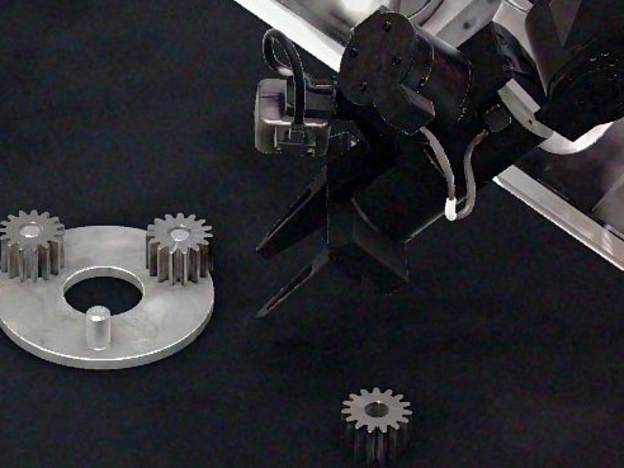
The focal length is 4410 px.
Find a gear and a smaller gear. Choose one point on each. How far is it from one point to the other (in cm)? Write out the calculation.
Gear: pixel (17, 247), depth ≈ 273.6 cm
Smaller gear: pixel (390, 422), depth ≈ 259.4 cm
Gap across the image ≈ 23.9 cm
Depth gap = 273.6 - 259.4 = 14.2 cm
Distance = √(gap across the image² + depth gap²) = √(23.9² + 14.2²) = 27.8 cm
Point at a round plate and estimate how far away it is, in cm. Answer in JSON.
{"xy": [140, 331], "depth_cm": 270.0}
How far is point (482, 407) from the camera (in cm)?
264.4
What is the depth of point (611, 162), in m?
2.929
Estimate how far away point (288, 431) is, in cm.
263.0
